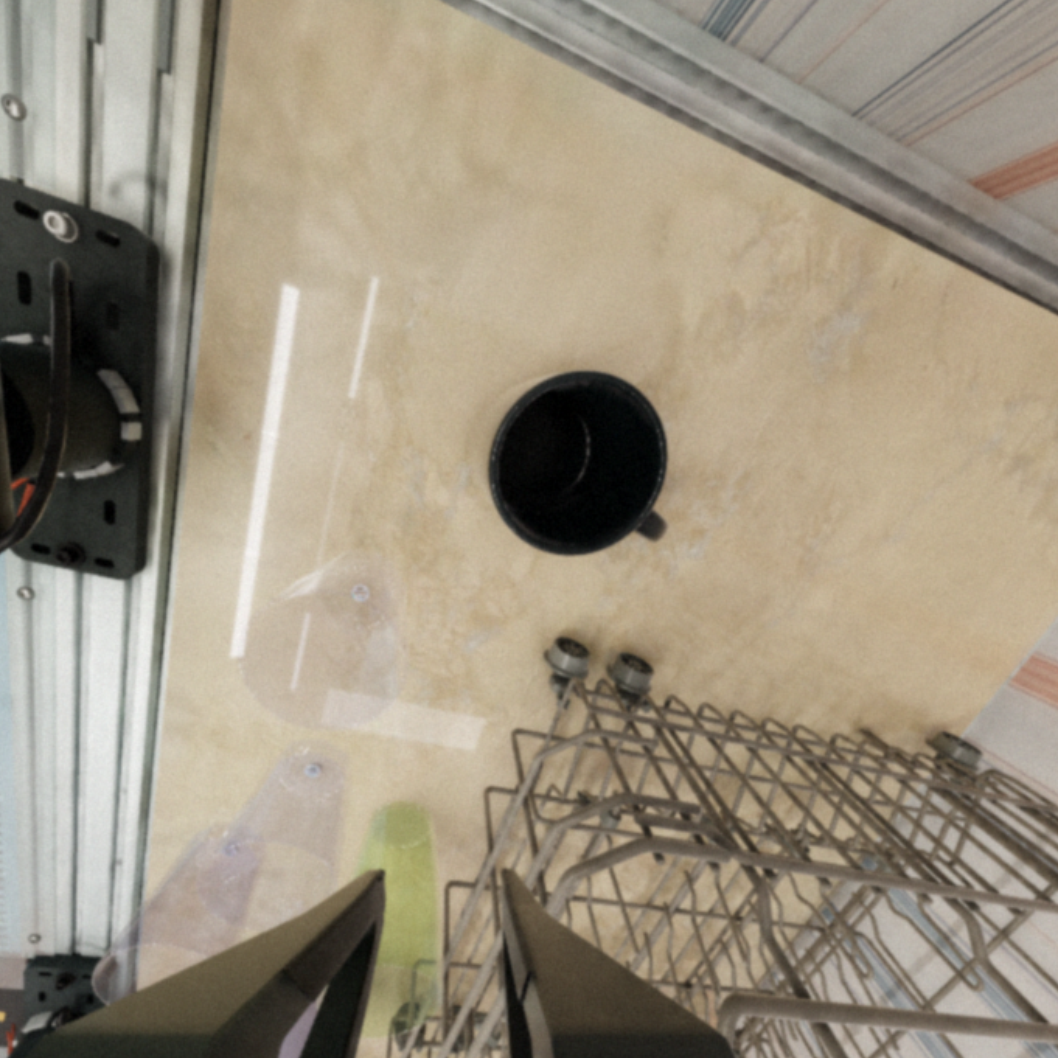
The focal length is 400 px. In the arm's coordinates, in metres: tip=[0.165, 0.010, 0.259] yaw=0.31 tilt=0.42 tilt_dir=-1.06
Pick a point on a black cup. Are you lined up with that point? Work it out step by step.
Black cup: at (535, 452)
Going straight down, the gripper lands at: (446, 597)
Error right in the image ~ 0.061 m
Error up in the image ~ 0.103 m
Image right, in the arm's axes = (cos(yaw), sin(yaw)) = (cos(0.31), sin(0.31)) = (0.952, 0.305)
Image up, in the arm's axes = (-sin(yaw), cos(yaw)) = (-0.305, 0.952)
Move = error right * image right + error up * image up = 0.061 * (0.952, 0.305) + 0.103 * (-0.305, 0.952) = (0.027, 0.117) m
New position = tip + move = (0.165, 0.010) + (0.027, 0.117) = (0.192, 0.127) m
Length of the move = sqrt(0.027**2 + 0.117**2) = 0.120 m
Lined up (within 0.02 m)? 0.120 >= 0.02, so no
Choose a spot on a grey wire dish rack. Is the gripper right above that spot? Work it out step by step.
Grey wire dish rack: at (822, 1013)
Going straight down, the gripper lands at: (446, 597)
Error right in the image ~ 0.123 m
Error up in the image ~ -0.061 m
Image right, in the arm's axes = (cos(yaw), sin(yaw)) = (cos(0.31), sin(0.31)) = (0.952, 0.305)
Image up, in the arm's axes = (-sin(yaw), cos(yaw)) = (-0.305, 0.952)
Move = error right * image right + error up * image up = 0.123 * (0.952, 0.305) + (-0.061) * (-0.305, 0.952) = (0.136, -0.021) m
New position = tip + move = (0.165, 0.010) + (0.136, -0.021) = (0.301, -0.011) m
Length of the move = sqrt(0.136**2 + (-0.021)**2) = 0.138 m
Lined up (within 0.02 m)? 0.138 >= 0.02, so no
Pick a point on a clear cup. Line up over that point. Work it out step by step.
Clear cup: at (331, 637)
Going straight down, the gripper lands at: (446, 597)
Error right in the image ~ -0.077 m
Error up in the image ~ -0.015 m
Image right, in the arm's axes = (cos(yaw), sin(yaw)) = (cos(0.31), sin(0.31)) = (0.952, 0.305)
Image up, in the arm's axes = (-sin(yaw), cos(yaw)) = (-0.305, 0.952)
Move = error right * image right + error up * image up = -0.077 * (0.952, 0.305) + (-0.015) * (-0.305, 0.952) = (-0.069, -0.038) m
New position = tip + move = (0.165, 0.010) + (-0.069, -0.038) = (0.096, -0.028) m
Length of the move = sqrt((-0.069)**2 + (-0.038)**2) = 0.079 m
Lined up before moving (within 0.02 m)? 0.079 >= 0.02, so no
